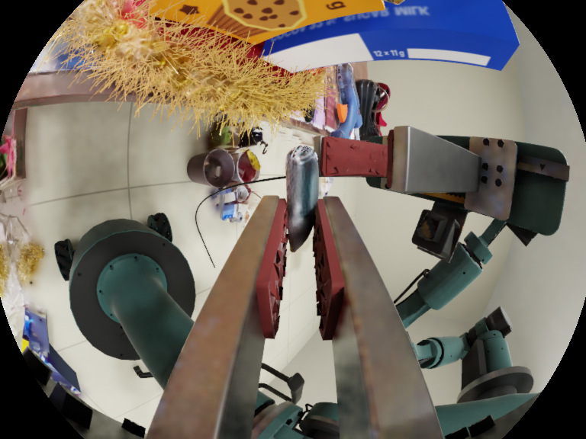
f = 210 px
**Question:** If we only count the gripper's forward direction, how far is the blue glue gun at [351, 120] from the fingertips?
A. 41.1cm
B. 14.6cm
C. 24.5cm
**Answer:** A. 41.1cm

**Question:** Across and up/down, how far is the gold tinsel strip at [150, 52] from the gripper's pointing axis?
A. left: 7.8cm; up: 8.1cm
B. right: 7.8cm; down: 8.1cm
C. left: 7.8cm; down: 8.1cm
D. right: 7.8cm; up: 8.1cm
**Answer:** A. left: 7.8cm; up: 8.1cm

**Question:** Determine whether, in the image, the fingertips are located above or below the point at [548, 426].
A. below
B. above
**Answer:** B. above

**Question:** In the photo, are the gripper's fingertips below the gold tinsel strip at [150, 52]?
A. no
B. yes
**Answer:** B. yes

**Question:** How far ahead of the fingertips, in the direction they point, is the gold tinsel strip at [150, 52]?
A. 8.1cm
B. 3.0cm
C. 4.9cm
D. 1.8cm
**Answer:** B. 3.0cm

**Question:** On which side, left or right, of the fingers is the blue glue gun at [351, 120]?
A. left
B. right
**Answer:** B. right

